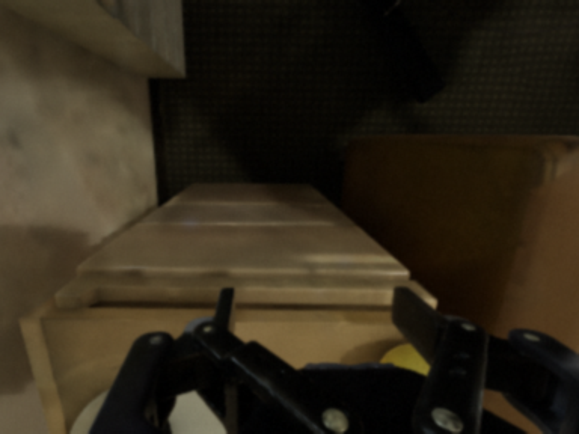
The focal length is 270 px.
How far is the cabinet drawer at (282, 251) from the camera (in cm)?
35.4
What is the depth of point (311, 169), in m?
0.94
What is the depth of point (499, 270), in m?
0.29
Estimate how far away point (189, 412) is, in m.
0.27
